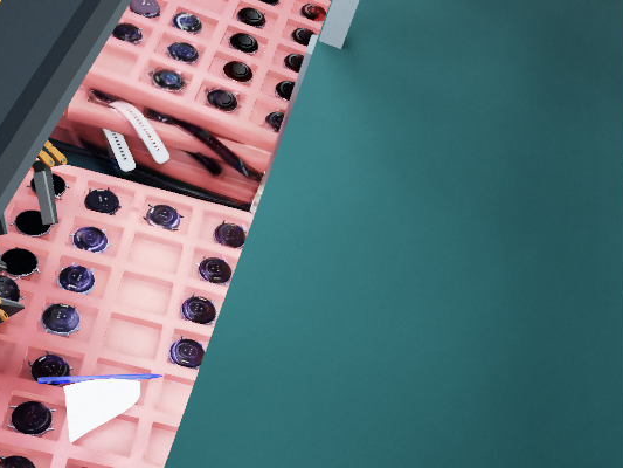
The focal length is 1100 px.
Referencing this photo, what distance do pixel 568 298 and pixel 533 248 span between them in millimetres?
68

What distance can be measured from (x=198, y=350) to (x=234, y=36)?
51.3cm

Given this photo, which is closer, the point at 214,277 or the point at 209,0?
the point at 214,277

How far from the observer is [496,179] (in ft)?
3.936

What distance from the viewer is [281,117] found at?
1.506 meters

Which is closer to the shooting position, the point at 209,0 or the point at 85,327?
the point at 85,327

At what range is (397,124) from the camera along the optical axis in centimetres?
121.7

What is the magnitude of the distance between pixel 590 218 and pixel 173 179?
59.0cm

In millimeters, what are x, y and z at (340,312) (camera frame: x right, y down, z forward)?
(27, 72, 1010)

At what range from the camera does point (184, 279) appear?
54.09 inches

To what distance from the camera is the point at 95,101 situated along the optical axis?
4.836 ft

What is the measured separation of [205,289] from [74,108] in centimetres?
30.5

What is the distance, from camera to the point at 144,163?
1508 millimetres

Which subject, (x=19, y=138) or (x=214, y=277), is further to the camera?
(x=214, y=277)

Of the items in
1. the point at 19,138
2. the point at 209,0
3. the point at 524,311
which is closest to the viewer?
the point at 19,138

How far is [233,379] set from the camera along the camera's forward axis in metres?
0.928

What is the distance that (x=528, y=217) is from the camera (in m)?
1.173

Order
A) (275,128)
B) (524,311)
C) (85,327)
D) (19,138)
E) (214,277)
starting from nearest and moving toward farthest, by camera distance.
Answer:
(19,138) → (524,311) → (85,327) → (214,277) → (275,128)

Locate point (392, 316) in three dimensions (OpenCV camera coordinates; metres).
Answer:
(0.075, 0.077, 1.025)

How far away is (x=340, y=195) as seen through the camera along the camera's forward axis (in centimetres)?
111.5

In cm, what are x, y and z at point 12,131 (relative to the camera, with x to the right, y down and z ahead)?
(-11.5, -3.9, 42.6)

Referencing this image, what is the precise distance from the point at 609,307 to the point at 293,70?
65.5 cm

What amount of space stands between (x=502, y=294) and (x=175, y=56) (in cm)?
65.9
